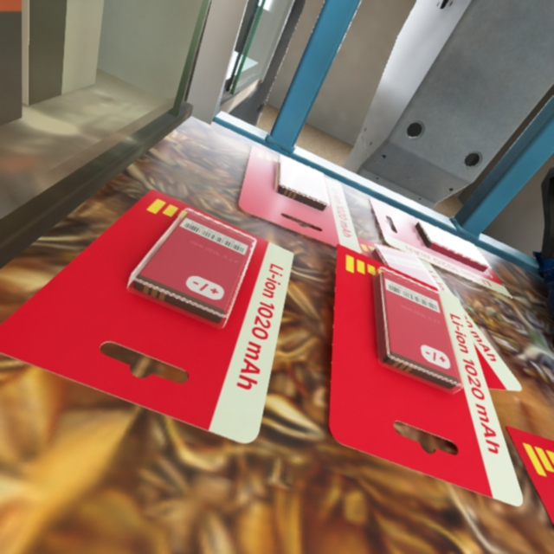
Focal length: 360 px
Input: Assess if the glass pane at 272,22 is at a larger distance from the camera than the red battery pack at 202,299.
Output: Yes
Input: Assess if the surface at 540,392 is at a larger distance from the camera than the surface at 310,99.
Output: No
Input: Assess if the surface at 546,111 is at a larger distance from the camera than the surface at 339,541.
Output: Yes
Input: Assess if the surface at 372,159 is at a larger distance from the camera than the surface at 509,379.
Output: Yes
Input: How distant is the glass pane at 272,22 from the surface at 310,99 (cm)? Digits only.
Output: 42.2
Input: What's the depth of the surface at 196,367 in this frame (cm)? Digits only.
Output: 11.8
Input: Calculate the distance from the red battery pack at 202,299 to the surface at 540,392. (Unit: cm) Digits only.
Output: 18.8
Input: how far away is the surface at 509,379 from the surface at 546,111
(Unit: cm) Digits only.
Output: 22.2
